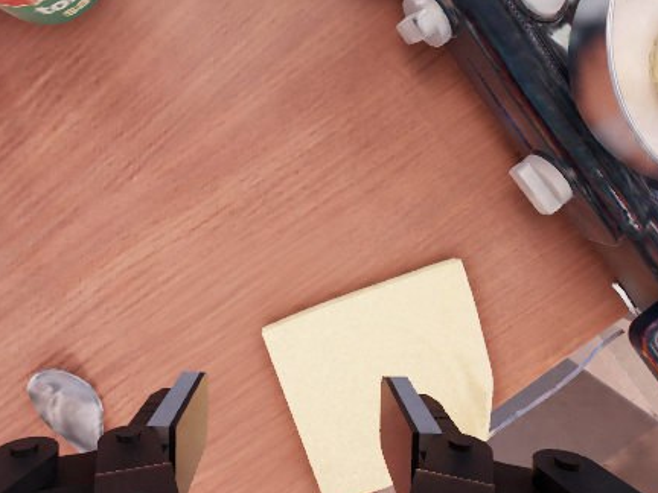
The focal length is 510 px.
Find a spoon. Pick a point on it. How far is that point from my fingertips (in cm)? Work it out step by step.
Where the fingertips would meet: at (293, 412), depth: about 14.4 cm
Spoon: at (63, 394), depth: about 26.6 cm
Forward = object depth - fingertip depth = 26.6 - 14.4 = 12.2 cm
Right of the fingertips: about -11.9 cm
Down from the fingertips: about 3.8 cm
Total distance = sqrt(forward^2 + right^2 + down^2) = sqrt(12.2^2 + (-11.9)^2 + 3.8^2) = 17.5 cm
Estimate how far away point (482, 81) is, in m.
0.232
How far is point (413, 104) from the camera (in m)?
0.252
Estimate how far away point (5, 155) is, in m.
0.253
